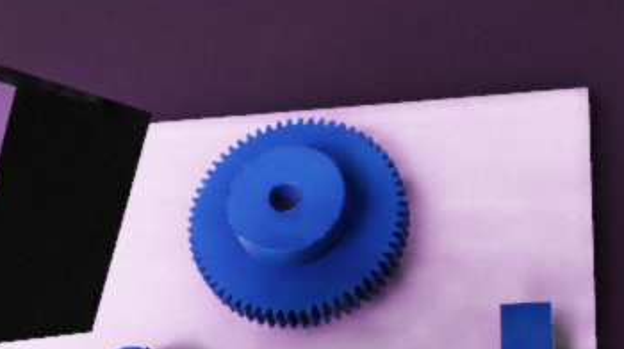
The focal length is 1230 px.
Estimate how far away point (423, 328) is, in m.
0.331
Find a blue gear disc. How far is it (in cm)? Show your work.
Pixel: (303, 257)
Edge pixels: (192, 259), (404, 188)
Span in pixels = √((404 − 192)² + (259 − 188)²) = 224 px
Physical span ≈ 6.2 cm
Depth = focal length × physical span / span in pixels = 1230 × 6.2 / 224 = 34.0 cm
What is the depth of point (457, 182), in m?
0.344
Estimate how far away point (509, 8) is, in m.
0.367
